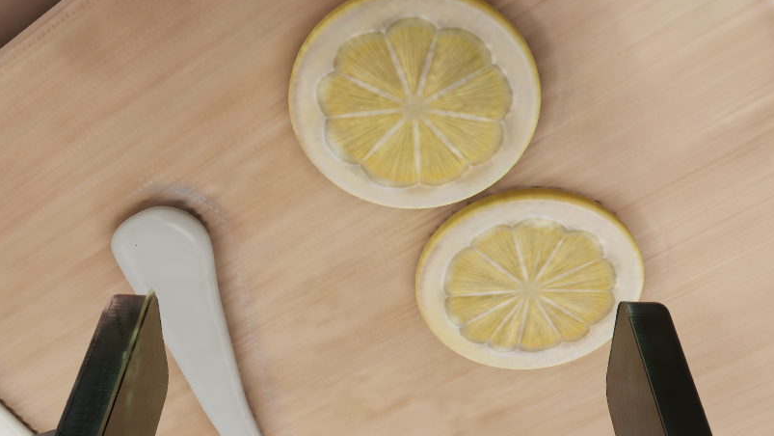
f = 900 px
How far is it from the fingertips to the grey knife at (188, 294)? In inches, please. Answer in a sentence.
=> The Euclidean distance from the gripper fingertips to the grey knife at (188, 294) is 3.8 in.
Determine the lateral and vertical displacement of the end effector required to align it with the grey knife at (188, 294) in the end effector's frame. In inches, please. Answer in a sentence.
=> Move the gripper 2.2 in to the left and 1.9 in down.
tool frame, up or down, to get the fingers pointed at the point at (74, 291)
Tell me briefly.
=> Move the gripper down.
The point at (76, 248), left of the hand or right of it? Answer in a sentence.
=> Horizontally, the point at (76, 248) is offset from the gripper to the left.
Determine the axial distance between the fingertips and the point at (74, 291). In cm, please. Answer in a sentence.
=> Along the tool axis, the point at (74, 291) sits beyond the tool tip by 7.0 cm.
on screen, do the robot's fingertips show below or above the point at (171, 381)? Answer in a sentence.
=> The robot's fingertips appear above the point at (171, 381) in the photo.
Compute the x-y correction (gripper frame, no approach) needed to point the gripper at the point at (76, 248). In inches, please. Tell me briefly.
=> Move 3.3 in to the left and 1.5 in down.
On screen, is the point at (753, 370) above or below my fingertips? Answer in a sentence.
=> The point at (753, 370) appears below the fingertips in the image.
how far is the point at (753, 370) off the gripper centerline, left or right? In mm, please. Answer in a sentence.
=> With respect to the gripper tips, the lateral displacement of the point at (753, 370) is 103 mm to the right.
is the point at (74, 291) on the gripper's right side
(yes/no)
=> No.
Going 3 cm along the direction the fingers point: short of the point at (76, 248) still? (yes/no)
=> Yes.
